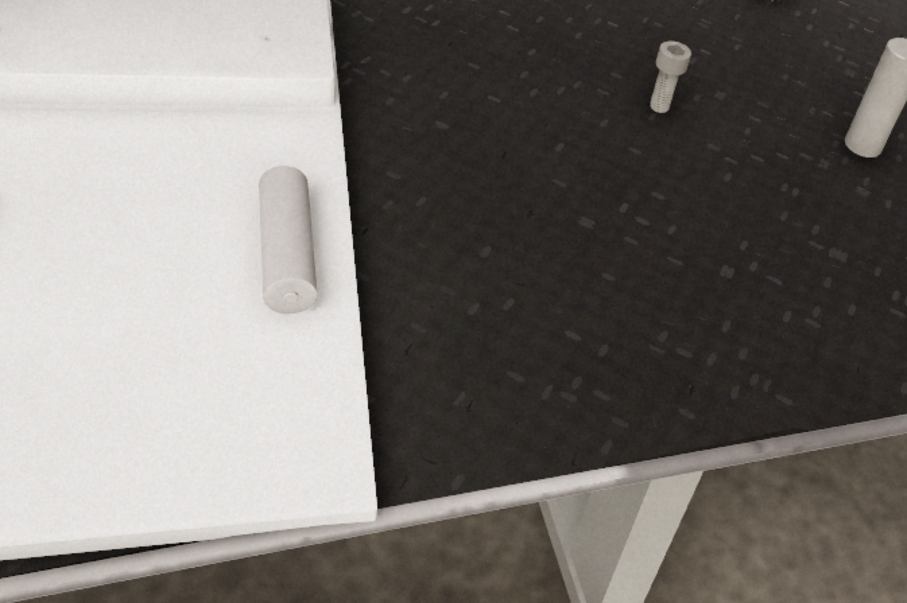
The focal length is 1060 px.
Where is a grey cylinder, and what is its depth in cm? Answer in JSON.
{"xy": [289, 259], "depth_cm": 31.0}
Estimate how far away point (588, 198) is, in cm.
38.9
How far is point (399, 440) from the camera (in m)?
0.298
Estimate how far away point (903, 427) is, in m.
0.334
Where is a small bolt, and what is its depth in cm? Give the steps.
Position in the image: (662, 96)
Opposite edges: (659, 112), (677, 41)
Span in the image = √((677 − 659)² + (112 − 41)²) = 73 px
True span ≈ 3.0 cm
Distance from the camera = focal length × true span / span in the image = 1060 × 3.0 / 73 = 43.6 cm
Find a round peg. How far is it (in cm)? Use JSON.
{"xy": [898, 82], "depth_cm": 41.3}
